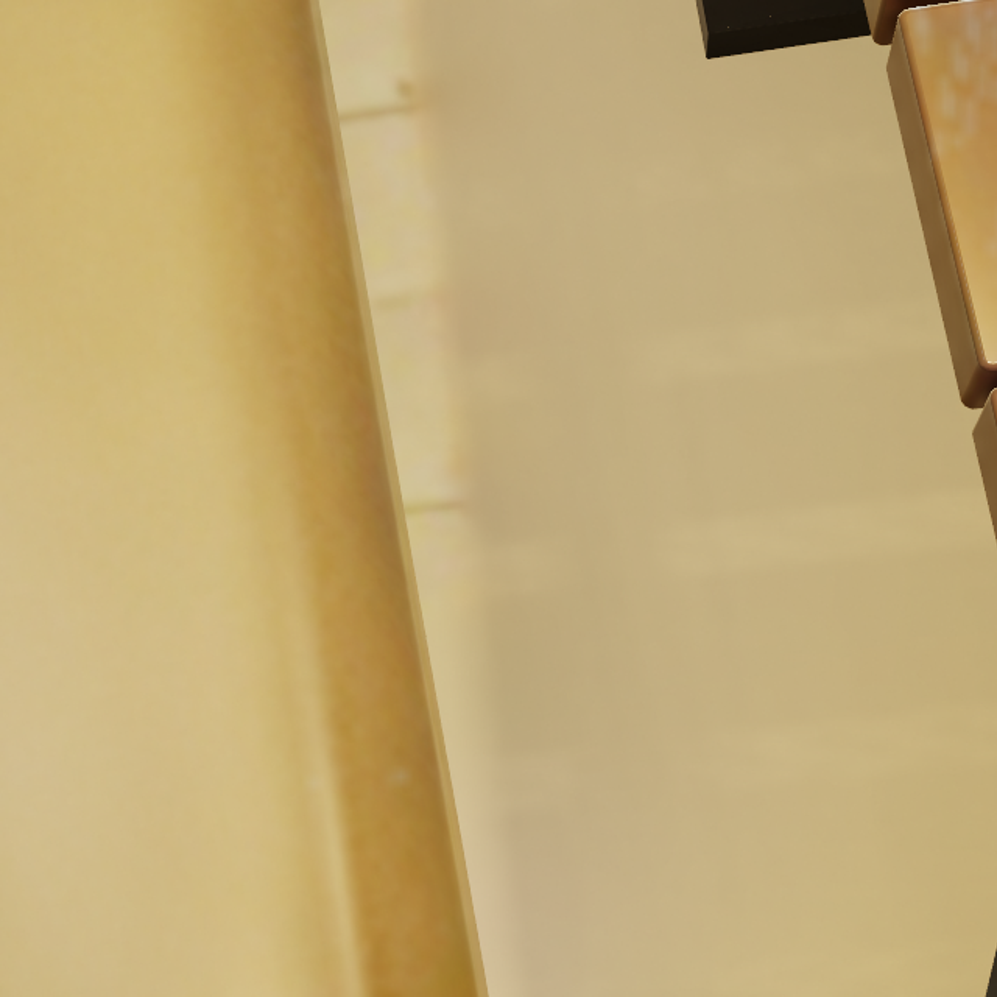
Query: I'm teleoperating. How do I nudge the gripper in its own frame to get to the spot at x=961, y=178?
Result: Right by 13.1 centimetres, down by 3.2 centimetres, forward by 23.9 centimetres.
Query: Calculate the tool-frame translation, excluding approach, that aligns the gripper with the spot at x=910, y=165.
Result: Right by 12.8 centimetres, down by 3.6 centimetres.
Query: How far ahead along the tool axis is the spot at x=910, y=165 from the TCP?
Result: 25.9 centimetres.
